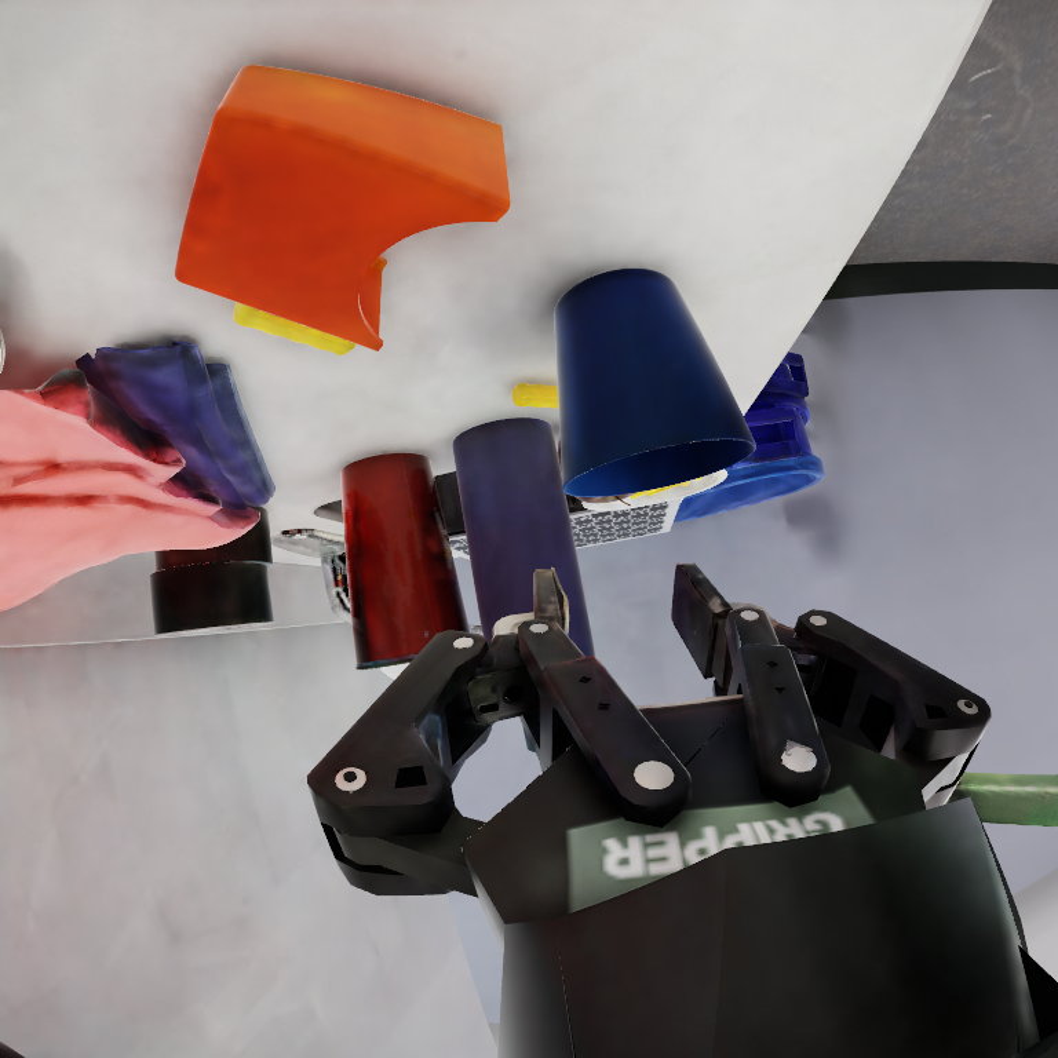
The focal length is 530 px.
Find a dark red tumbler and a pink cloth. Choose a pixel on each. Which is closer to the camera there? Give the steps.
Dark red tumbler: at (393, 616), depth: about 33.6 cm
Pink cloth: at (65, 438), depth: about 15.4 cm
Comparison: 15.4 < 33.6
Answer: pink cloth
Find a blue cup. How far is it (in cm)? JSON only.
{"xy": [609, 375], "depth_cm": 18.0}
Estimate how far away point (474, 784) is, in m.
1.635
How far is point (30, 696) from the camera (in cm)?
30.3
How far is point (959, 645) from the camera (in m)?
1.400
